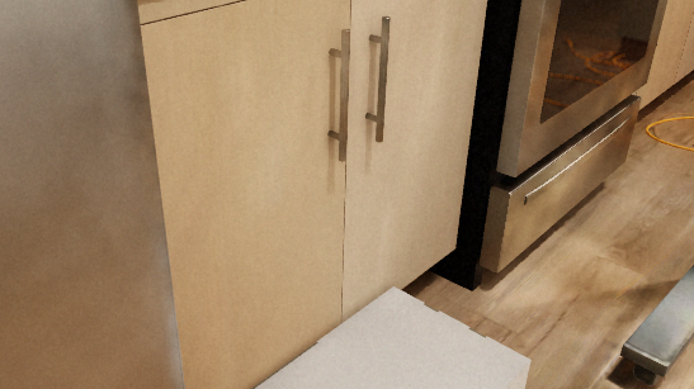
What distance is pixel (x=32, y=200) from the camera at? Reply in plain English. Its depth is about 45.7 cm.
What distance is the low cabinet door at (x=397, y=61) from the camera at? Reply in plain English. Its depth is about 108.7 cm.
What distance is pixel (x=503, y=261) from the camera at? Reply in plain English. Its depth is about 148.6 cm.
What distance is pixel (x=475, y=42) from the camera at? Reply in plain English. Its depth is about 126.0 cm.
What distance is pixel (x=8, y=148) from the camera at? Reply in plain English. Its depth is about 43.0 cm.
What distance is pixel (x=60, y=159) from the camera at? Reply in plain English. Its depth is about 46.5 cm.
